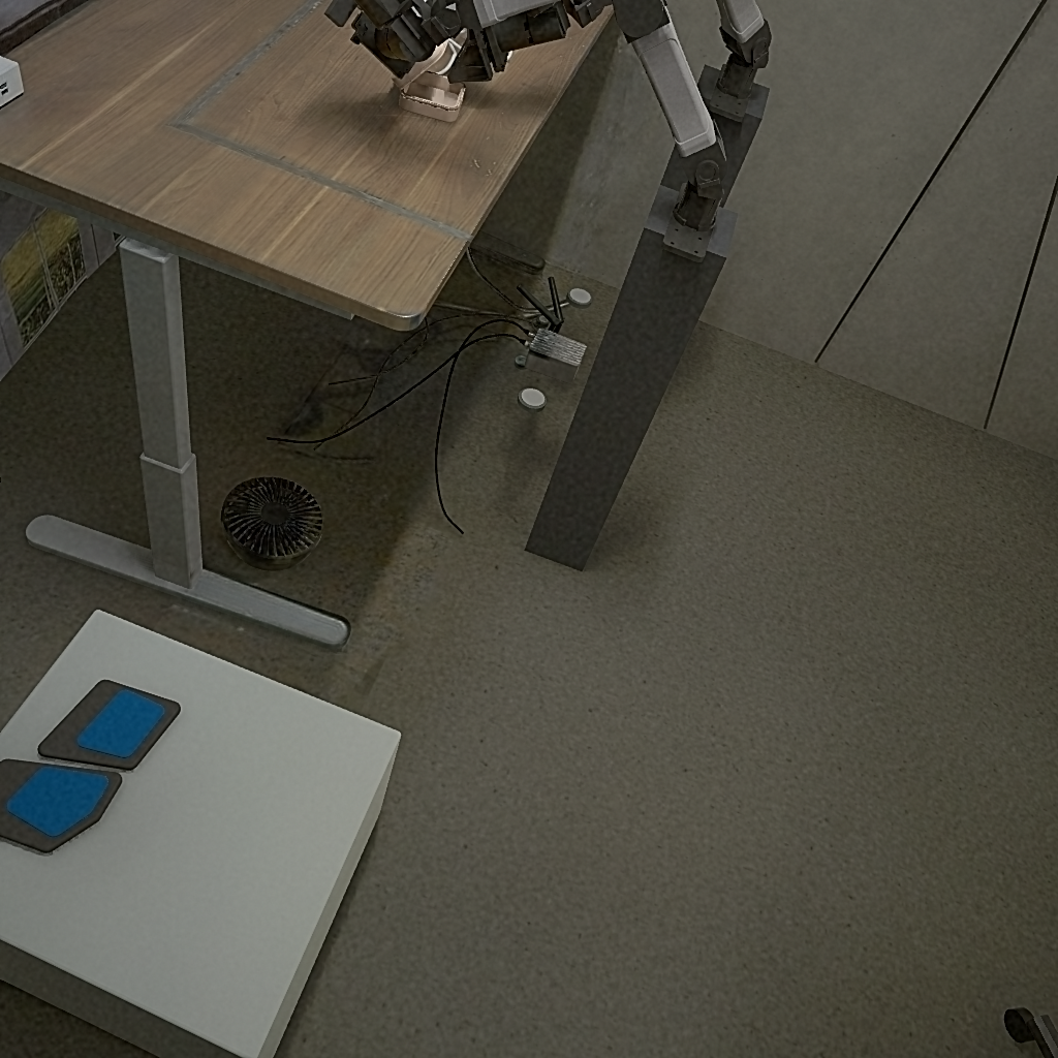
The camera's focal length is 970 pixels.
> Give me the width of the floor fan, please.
roughly 21 centimetres
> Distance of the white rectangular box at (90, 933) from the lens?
roughly 125 centimetres
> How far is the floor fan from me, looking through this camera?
roughly 197 centimetres
